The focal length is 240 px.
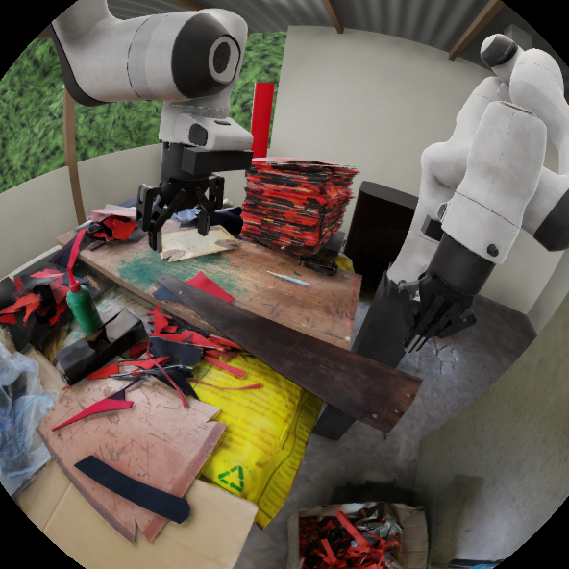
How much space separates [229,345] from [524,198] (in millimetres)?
449

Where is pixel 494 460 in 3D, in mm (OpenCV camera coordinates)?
(681, 583, 423)

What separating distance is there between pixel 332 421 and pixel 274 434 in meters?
0.777

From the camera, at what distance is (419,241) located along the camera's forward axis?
50.7 centimetres

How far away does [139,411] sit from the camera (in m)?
0.262

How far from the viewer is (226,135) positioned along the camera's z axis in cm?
21.5

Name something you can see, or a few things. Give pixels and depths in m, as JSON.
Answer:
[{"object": "stacked patterned sheets", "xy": [318, 237], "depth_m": 0.607}]

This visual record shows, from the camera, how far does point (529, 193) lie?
5.44 inches

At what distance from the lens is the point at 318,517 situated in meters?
0.626

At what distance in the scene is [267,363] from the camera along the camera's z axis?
13.35 inches

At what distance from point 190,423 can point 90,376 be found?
197mm

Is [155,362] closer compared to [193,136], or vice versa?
[193,136]

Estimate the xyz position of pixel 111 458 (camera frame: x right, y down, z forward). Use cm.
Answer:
(-21.7, 21.7, 19.1)

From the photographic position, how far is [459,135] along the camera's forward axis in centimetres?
34.6

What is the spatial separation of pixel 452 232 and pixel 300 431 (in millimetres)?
325

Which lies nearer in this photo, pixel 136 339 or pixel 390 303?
pixel 136 339

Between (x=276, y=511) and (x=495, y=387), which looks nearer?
(x=276, y=511)

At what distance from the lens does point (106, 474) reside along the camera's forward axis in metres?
0.169
